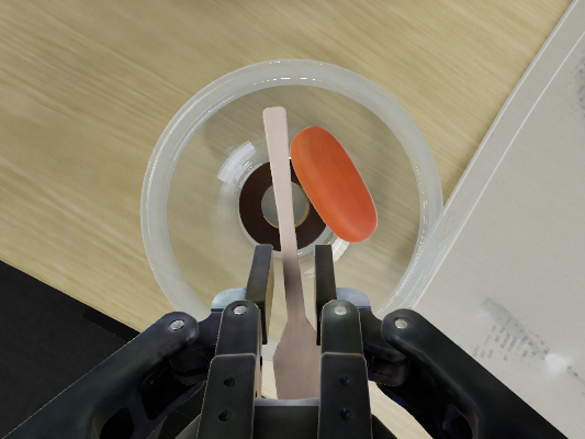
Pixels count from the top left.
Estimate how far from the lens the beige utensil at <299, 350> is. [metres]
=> 0.165 metres
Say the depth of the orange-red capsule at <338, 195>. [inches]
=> 10.3 inches
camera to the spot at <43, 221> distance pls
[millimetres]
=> 290 millimetres
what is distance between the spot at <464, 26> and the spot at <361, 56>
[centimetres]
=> 8.7 centimetres
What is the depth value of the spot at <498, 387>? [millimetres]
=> 100 millimetres
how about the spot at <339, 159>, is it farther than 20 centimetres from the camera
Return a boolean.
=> true
